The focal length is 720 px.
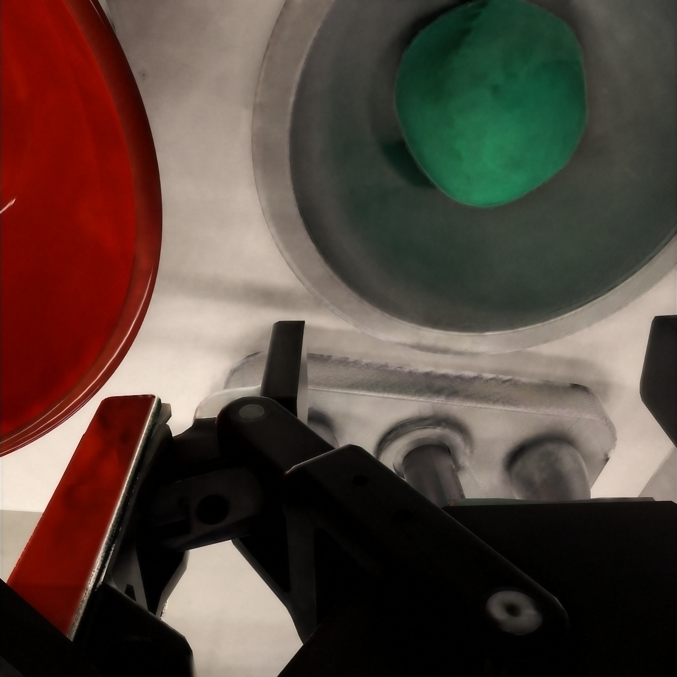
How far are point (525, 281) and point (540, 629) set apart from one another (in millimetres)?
221

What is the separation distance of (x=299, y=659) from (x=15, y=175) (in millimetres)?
154

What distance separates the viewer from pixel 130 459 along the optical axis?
0.102m

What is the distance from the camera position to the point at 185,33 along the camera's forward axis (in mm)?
196

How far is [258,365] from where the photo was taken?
0.257 metres

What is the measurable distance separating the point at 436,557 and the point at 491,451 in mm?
204

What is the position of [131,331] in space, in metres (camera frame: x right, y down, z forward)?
(-0.046, -0.001, 0.159)

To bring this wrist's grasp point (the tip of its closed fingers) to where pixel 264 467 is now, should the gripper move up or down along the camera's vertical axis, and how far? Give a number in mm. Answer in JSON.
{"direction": "down", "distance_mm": 21}

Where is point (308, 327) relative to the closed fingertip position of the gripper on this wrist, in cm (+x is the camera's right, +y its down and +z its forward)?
(-4.2, -0.3, 8.4)

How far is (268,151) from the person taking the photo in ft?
0.712

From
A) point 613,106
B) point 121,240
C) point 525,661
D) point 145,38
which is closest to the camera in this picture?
point 525,661

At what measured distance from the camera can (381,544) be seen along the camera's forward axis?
0.281 ft

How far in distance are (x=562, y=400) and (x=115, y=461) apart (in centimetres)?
21.2

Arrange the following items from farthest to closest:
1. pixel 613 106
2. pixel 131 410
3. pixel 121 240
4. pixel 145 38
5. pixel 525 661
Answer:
pixel 613 106
pixel 145 38
pixel 121 240
pixel 131 410
pixel 525 661

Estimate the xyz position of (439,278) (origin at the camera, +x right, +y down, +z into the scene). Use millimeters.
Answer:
(40, -23, 283)

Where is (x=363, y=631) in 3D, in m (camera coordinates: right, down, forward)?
(0.003, 0.034, 0.082)

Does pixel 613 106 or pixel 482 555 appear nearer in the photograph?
pixel 482 555

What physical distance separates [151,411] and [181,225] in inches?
5.01

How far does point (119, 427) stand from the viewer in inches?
4.33

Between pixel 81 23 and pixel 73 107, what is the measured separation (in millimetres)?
45

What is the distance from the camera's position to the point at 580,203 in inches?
11.11

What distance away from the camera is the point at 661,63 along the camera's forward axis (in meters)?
0.249

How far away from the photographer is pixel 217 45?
19.9 centimetres

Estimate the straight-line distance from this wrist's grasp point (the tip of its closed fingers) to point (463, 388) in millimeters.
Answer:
99

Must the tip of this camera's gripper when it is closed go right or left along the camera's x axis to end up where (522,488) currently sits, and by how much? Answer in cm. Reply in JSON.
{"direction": "right", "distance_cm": 3.9}

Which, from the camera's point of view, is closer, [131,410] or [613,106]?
[131,410]
